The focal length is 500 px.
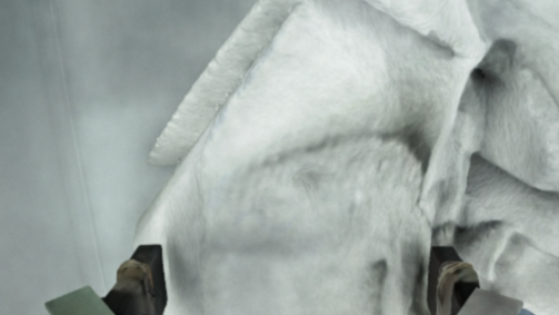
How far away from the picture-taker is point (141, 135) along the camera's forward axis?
0.225m

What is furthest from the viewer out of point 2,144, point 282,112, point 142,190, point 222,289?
point 142,190

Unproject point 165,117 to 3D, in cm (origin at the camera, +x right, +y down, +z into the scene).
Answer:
(-5.1, -1.8, 22.2)

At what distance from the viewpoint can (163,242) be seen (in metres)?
0.172

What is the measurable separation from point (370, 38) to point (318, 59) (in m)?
0.016

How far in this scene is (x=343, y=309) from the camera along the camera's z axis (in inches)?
5.54

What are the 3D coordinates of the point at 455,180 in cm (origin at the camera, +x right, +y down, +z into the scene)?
(6.4, 0.8, 17.7)

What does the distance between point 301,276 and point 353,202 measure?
0.024 m

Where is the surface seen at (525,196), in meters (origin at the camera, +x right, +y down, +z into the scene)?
(0.081, 0.013, 0.161)

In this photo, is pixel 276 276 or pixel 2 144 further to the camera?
pixel 2 144

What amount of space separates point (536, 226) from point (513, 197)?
0.49 inches

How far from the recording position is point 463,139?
0.549 ft

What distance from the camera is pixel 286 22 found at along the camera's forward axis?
0.332ft

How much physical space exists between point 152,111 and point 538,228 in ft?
0.522

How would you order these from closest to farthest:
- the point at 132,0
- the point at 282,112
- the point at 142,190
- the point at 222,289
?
the point at 282,112, the point at 222,289, the point at 132,0, the point at 142,190

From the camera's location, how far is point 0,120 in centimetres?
18.4

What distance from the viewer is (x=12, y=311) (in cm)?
18.9

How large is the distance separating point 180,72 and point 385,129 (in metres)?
0.121

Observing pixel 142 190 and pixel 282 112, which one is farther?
pixel 142 190

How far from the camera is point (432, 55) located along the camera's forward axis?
0.423 feet

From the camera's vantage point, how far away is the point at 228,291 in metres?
0.136

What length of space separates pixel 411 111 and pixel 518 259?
2.98 inches

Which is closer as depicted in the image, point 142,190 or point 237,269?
point 237,269
